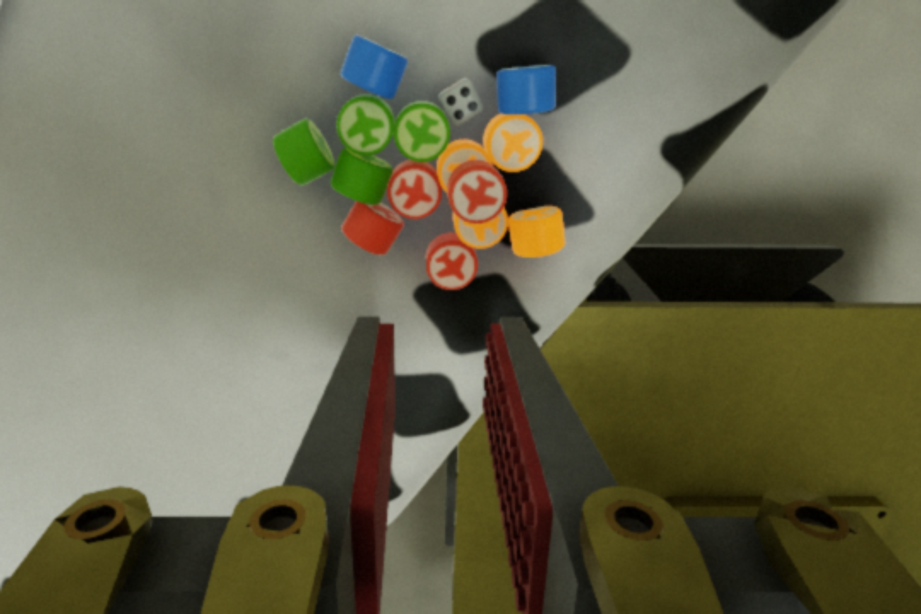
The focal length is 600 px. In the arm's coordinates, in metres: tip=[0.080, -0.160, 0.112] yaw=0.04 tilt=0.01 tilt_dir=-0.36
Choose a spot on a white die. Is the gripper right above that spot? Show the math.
White die: pixel (459, 110)
Spot straight below the gripper: (436, 321)
Error right in the image: about 0.004 m
Error up in the image: about 0.052 m
Image right, in the arm's axes = (cos(yaw), sin(yaw)) = (cos(0.04), sin(0.04)) = (0.999, 0.040)
Image up, in the arm's axes = (-sin(yaw), cos(yaw)) = (-0.040, 0.999)
Move = error right * image right + error up * image up = 0.004 * (0.999, 0.040) + 0.052 * (-0.040, 0.999) = (0.002, 0.052) m
Target = tip + move = (0.080, -0.160) + (0.002, 0.052) = (0.082, -0.108) m
Length of the move = sqrt(0.002^2 + 0.052^2) = 0.052 m
Lined up (within 0.02 m)? 0.052 >= 0.02, so no
